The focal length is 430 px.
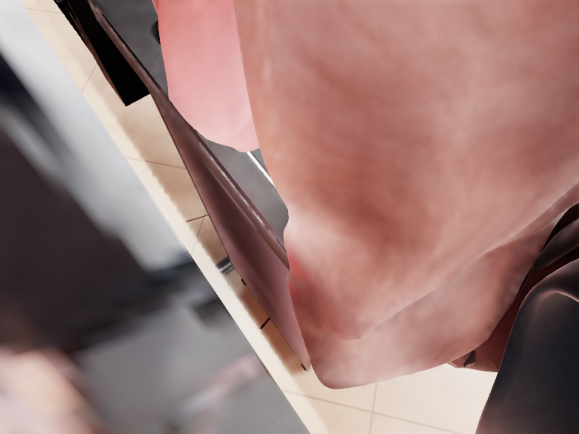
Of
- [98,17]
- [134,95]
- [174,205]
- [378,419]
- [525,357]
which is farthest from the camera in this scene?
[174,205]

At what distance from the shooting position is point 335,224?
0.164m

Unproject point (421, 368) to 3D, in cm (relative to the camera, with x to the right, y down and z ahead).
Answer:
(12.7, 14.5, 41.1)

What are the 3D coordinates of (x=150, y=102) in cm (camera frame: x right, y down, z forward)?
(-48.7, -40.0, 150.0)

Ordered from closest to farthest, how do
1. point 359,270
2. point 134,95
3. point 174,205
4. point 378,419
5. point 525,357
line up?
point 359,270, point 525,357, point 134,95, point 378,419, point 174,205

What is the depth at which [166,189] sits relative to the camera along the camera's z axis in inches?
53.29

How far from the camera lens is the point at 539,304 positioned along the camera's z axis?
26.7cm

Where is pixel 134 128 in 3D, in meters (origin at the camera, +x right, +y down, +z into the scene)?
(-0.526, -0.301, 1.456)

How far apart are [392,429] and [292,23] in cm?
115.2

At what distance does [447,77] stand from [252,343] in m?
1.124

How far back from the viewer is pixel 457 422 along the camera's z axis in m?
1.062

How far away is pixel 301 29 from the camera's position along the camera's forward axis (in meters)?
0.087

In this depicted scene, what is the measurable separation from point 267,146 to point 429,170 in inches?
1.83

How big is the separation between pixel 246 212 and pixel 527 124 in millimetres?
223

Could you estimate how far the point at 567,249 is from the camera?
0.249 m

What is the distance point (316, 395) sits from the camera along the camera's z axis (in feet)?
3.588

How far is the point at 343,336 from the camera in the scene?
0.848 feet

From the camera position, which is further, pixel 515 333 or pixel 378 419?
pixel 378 419

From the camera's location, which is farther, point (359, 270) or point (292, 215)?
point (359, 270)

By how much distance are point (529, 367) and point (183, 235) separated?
1.086 metres

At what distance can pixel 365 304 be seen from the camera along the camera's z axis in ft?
0.677

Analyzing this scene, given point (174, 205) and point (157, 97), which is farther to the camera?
point (174, 205)
